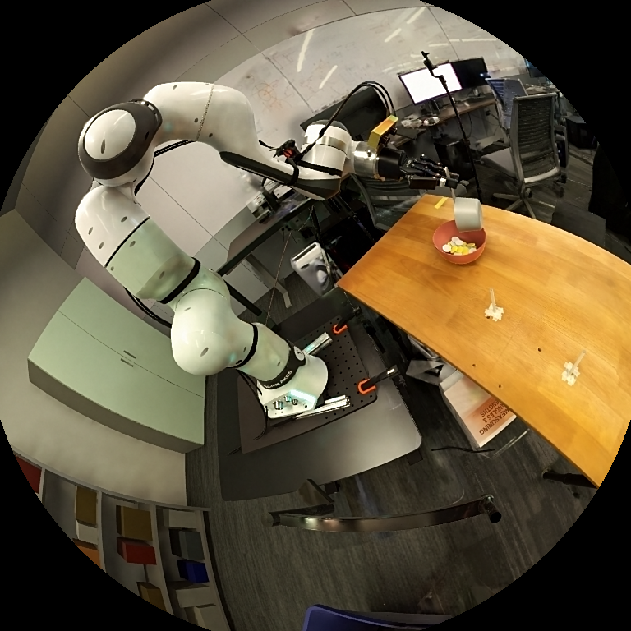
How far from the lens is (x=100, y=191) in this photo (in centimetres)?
18.3

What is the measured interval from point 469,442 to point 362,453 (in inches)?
31.75

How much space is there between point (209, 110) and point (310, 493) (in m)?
0.765

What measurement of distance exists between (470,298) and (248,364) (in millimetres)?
562

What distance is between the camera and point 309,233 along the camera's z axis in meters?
2.191

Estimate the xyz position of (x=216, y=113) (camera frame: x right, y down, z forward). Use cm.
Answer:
(-14.8, -30.1, 22.4)

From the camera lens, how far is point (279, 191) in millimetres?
1725

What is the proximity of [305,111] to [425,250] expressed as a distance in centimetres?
190.1

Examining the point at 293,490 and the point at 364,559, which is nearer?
the point at 293,490

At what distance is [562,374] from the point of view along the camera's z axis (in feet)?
0.882

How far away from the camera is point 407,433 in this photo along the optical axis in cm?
42.9

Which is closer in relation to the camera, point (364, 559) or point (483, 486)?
point (483, 486)

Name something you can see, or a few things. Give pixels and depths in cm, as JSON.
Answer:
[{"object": "red bowl", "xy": [481, 236], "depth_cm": 53.9}, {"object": "grey measuring cup", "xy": [462, 209], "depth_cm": 39.3}]

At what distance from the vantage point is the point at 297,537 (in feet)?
3.068

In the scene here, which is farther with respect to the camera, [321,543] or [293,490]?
[321,543]

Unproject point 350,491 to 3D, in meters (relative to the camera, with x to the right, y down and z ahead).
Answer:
(0.195, 0.982, 1.002)

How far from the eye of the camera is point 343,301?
0.767 metres

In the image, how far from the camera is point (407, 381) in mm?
1215
